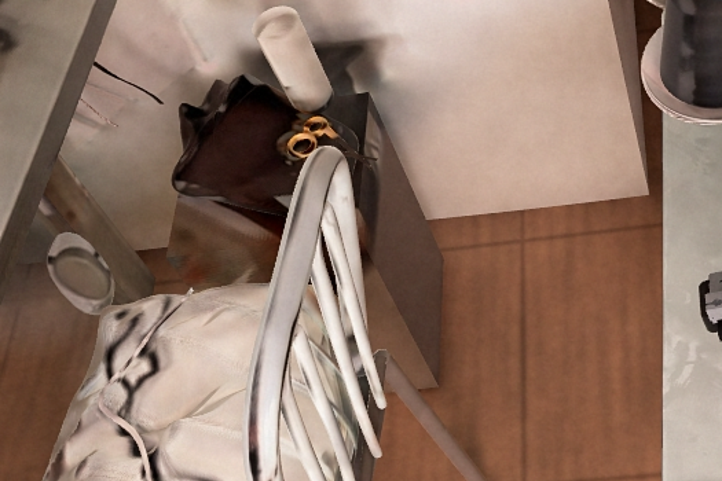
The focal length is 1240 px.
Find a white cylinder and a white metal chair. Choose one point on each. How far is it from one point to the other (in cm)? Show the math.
White cylinder: at (277, 39), depth ≈ 175.6 cm
White metal chair: at (305, 215), depth ≈ 118.1 cm
Offset across the image ≈ 33.0 cm
Depth offset = 175.6 - 118.1 = 57.5 cm
Total distance = sqrt(offset across the image^2 + depth offset^2) = sqrt(33.0^2 + 57.5^2) = 66.3 cm
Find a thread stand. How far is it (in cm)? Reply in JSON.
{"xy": [666, 101], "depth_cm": 111.8}
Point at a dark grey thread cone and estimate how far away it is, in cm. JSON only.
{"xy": [706, 17], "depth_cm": 99.6}
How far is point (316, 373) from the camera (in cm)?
125.5
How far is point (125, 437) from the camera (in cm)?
154.3
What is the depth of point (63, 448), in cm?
156.2
